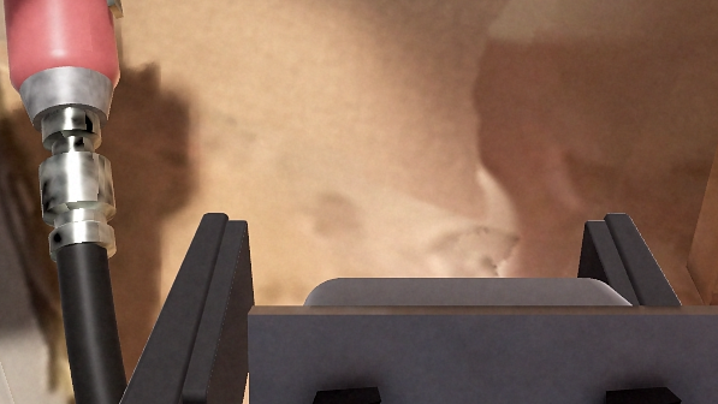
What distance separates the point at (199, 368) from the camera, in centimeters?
around 11.3 centimeters
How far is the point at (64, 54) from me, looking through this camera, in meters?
around 0.221 meters
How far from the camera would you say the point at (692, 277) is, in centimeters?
around 29.0 centimeters
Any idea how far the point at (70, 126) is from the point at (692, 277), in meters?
around 0.197 meters
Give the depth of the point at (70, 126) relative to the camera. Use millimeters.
around 219 millimeters
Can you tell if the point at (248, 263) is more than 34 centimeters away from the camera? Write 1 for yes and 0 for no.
0
